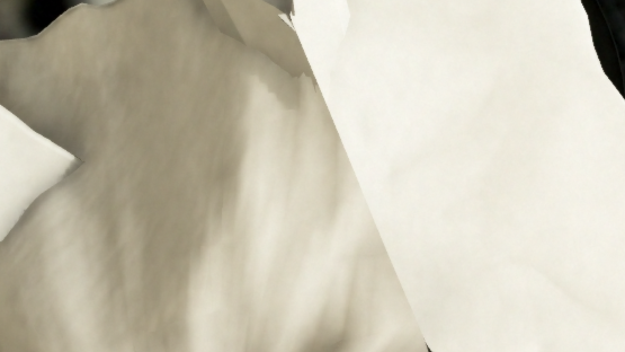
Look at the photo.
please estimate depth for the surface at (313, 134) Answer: I'd say 7.5 cm.
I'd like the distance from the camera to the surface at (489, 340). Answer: The surface at (489, 340) sits about 6.9 cm away.
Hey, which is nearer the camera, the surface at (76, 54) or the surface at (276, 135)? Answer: The surface at (276, 135) is closer to the camera.
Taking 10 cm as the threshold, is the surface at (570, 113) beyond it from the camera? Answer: nope
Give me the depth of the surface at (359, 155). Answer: It's roughly 7.5 cm from the lens.
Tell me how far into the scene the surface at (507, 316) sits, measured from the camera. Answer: Close to 7.1 cm.
